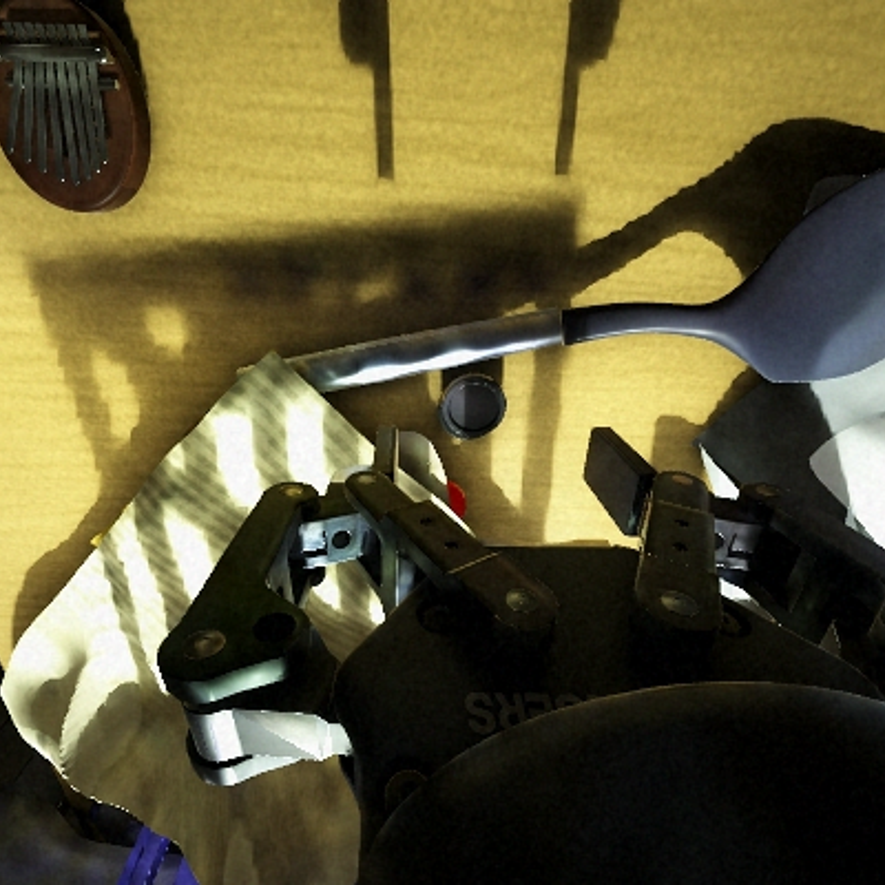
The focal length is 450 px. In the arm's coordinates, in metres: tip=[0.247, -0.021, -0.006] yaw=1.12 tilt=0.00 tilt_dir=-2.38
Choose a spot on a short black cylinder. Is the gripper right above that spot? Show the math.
Short black cylinder: at (470, 399)
Going straight down, the gripper lands at: (468, 394)
Offset right in the picture ≈ 0.000 m
Offset up in the picture ≈ -0.002 m
Picture right, in the arm's axes = (cos(yaw), sin(yaw)) = (cos(1.12), sin(1.12)) = (0.436, 0.900)
Picture up, in the arm's axes = (-sin(yaw), cos(yaw)) = (-0.900, 0.436)
Move = offset right × picture right + offset up × picture up = 0.000 × (0.436, 0.900) + (-0.002) × (-0.900, 0.436) = (0.002, -0.001) m
New position = tip + move = (0.247, -0.021) + (0.002, -0.001) = (0.249, -0.022) m
Distance to move = √(0.002² + (-0.001)²) = 0.002 m
Lined up (within 0.02 m)? 0.002 < 0.02, so yes
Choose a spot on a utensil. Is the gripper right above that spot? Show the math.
Utensil: at (883, 253)
Going straight down, the gripper lands at: (468, 394)
Offset right in the picture ≈ 0.173 m
Offset up in the picture ≈ 0.064 m
Picture right, in the arm's axes = (cos(yaw), sin(yaw)) = (cos(1.12), sin(1.12)) = (0.436, 0.900)
Picture up, in the arm's axes = (-sin(yaw), cos(yaw)) = (-0.900, 0.436)
Move = offset right × picture right + offset up × picture up = 0.173 × (0.436, 0.900) + 0.064 × (-0.900, 0.436) = (0.018, 0.184) m
New position = tip + move = (0.247, -0.021) + (0.018, 0.184) = (0.265, 0.163) m
Distance to move = √(0.018² + 0.184²) = 0.185 m
Lined up (within 0.02 m)? 0.185 ≥ 0.02, so no
